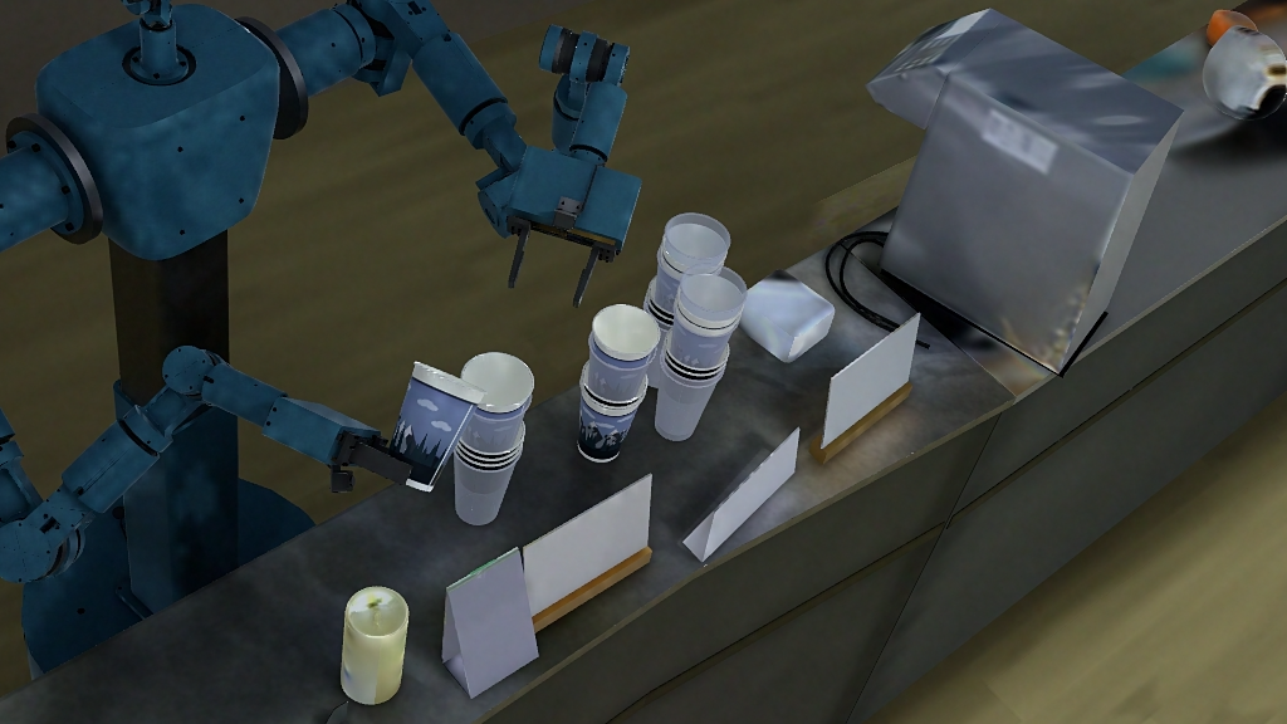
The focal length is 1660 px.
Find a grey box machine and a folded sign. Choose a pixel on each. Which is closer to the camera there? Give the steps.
Grey box machine: pixel (1051, 148), depth ≈ 237.1 cm
Folded sign: pixel (484, 639), depth ≈ 202.1 cm
Comparison: 202.1 < 237.1
Closer to the camera: folded sign
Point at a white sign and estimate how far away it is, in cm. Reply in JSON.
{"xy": [582, 556], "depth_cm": 211.0}
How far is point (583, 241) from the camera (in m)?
1.957
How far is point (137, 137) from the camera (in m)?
2.033
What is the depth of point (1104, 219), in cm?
238.6
